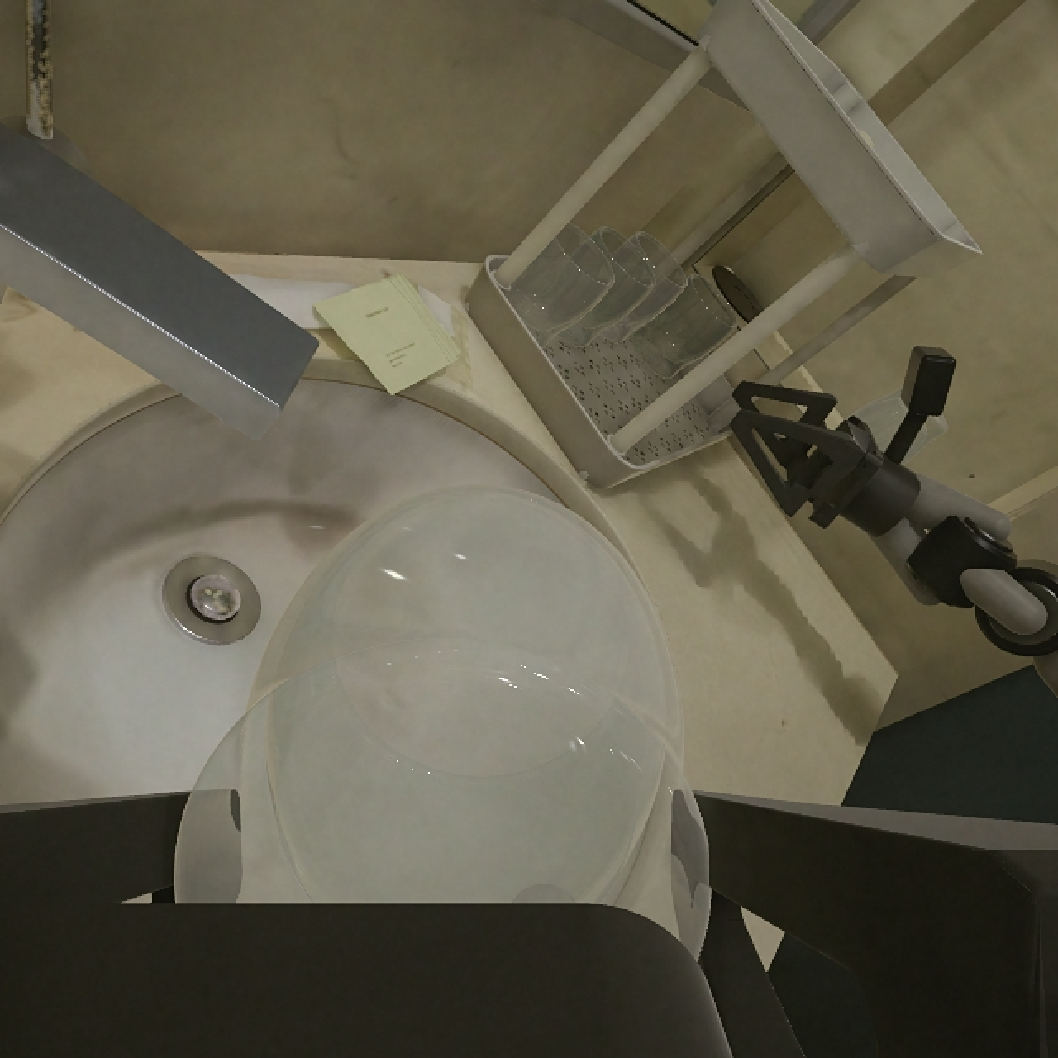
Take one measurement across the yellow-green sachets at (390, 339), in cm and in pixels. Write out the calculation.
True size ≈ 7.1 cm
Edges: (355, 289), (418, 380)
Apparent size = √((418 - 355)² + (380 - 289)²) = 111 px
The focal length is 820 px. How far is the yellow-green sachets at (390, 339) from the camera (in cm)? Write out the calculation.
Depth = focal length × true size / apparent size = 820 × 7.1 / 111 = 52.5 cm
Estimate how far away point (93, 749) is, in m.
0.43
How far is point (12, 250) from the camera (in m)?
0.23
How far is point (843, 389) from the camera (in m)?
0.89
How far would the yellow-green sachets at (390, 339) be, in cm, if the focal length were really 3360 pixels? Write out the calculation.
Depth = focal length × true size / apparent size = 3360 × 7.1 / 111 = 214.9 cm
